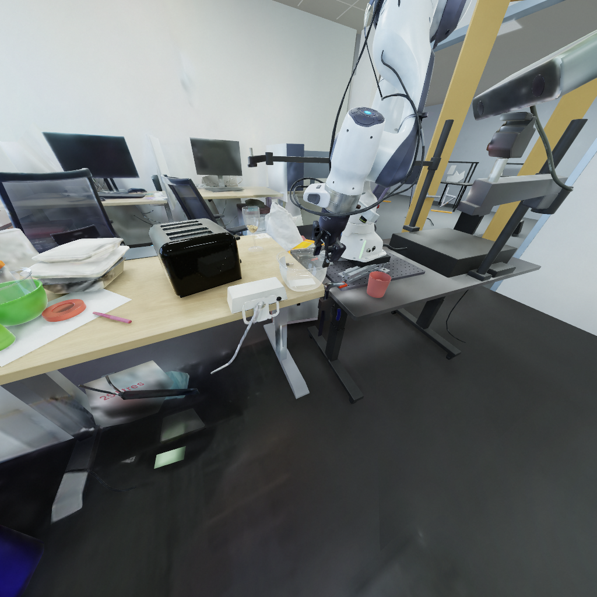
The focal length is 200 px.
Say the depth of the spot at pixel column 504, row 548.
around 0.725 m

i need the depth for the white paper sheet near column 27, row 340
around 0.510 m

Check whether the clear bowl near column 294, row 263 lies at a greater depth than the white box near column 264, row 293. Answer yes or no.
yes

